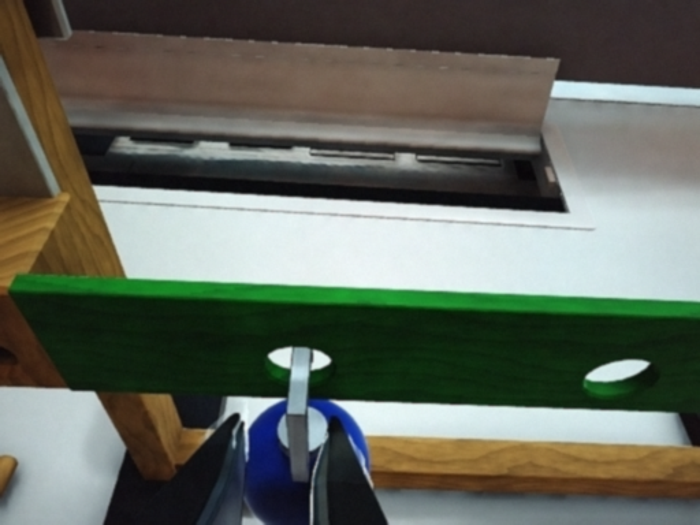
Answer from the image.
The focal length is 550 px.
Q1. Quick one: the green crossbar at pixel x=486, y=361 or the compartment lid at pixel x=183, y=104, which is farther out from the camera?
A1. compartment lid

Q2. Quick one: the surface at x=395, y=66 or the trestle at pixel x=461, y=466, which is farther out from the camera?
A2. surface at x=395, y=66

Q3. Quick one: the surface at x=587, y=104 or the surface at x=520, y=326, which is farther out from the camera?
A3. surface at x=587, y=104

Q4. Quick one: the surface at x=316, y=502 or the surface at x=540, y=394, which is farther out from the camera?
A4. surface at x=540, y=394

Q5. Quick one: the surface at x=557, y=490 or the surface at x=189, y=486, which is farther out from the camera?
A5. surface at x=557, y=490

